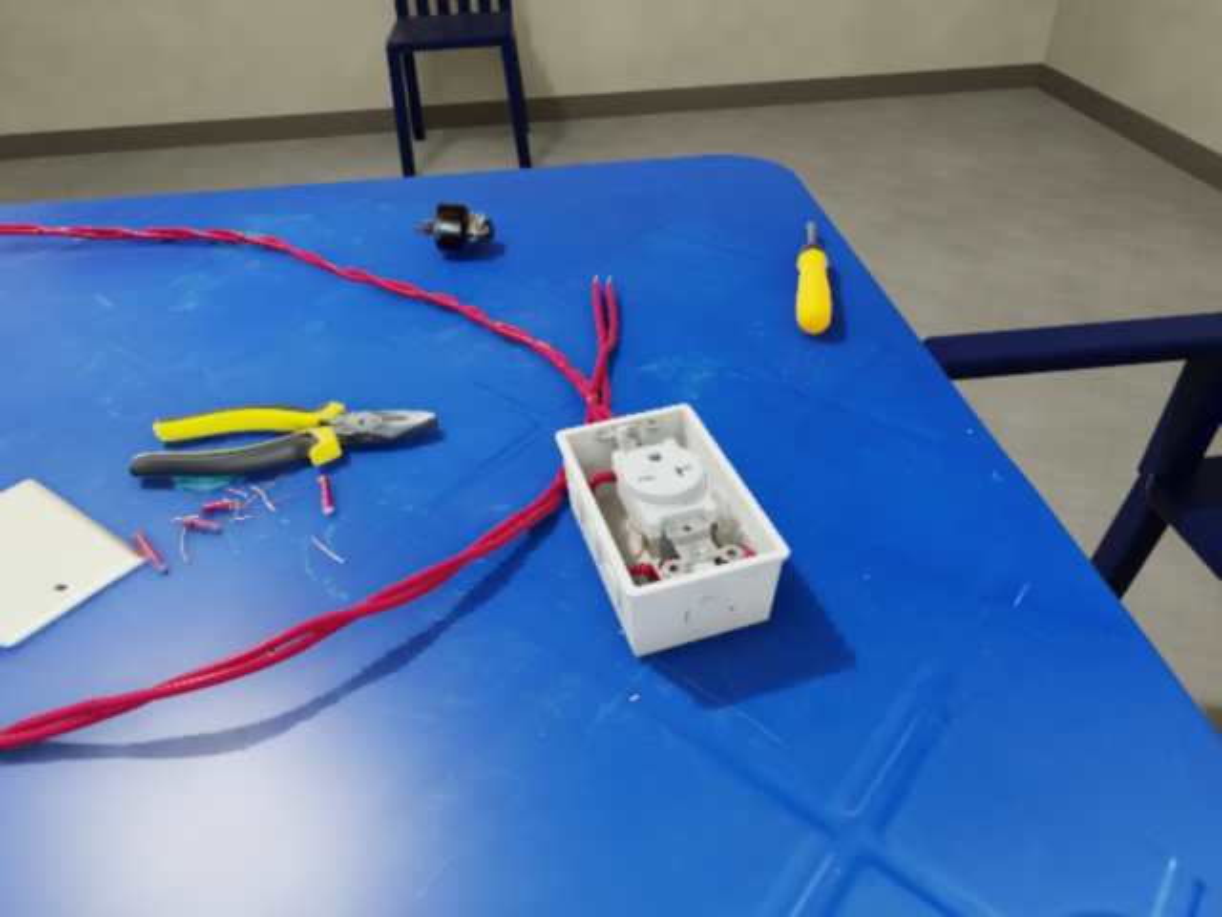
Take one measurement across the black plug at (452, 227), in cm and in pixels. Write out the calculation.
Actual span ≈ 5.9 cm
Opposite edges: (416, 227), (492, 227)
Span in the image = 492 − 416 = 76 px
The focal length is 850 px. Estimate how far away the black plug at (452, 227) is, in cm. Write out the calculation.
Distance = focal length × actual span ÷ span in the image = 850 × 5.9 ÷ 76 = 66.0 cm
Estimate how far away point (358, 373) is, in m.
0.537
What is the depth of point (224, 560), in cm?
40.9
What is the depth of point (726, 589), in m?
0.341
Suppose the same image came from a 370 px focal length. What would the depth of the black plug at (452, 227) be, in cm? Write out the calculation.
Distance = focal length × actual span ÷ span in the image = 370 × 5.9 ÷ 76 = 28.7 cm
